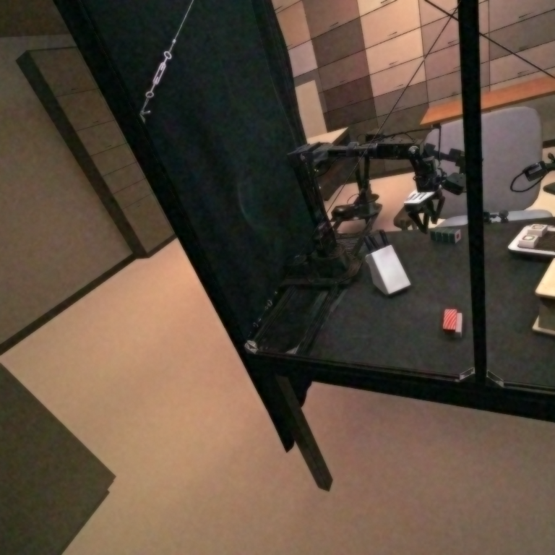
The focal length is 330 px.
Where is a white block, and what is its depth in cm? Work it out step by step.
Location: (386, 262)
Opposite edges: (376, 250), (396, 291)
Apparent span = √((396 − 376)² + (291 − 250)²) = 46 px
Physical span ≈ 13.7 cm
Distance from the camera = focal length × physical span / apparent span = 330 × 13.7 / 46 = 98.3 cm
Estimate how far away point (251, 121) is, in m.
1.066
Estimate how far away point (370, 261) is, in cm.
102.9
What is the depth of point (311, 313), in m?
1.069
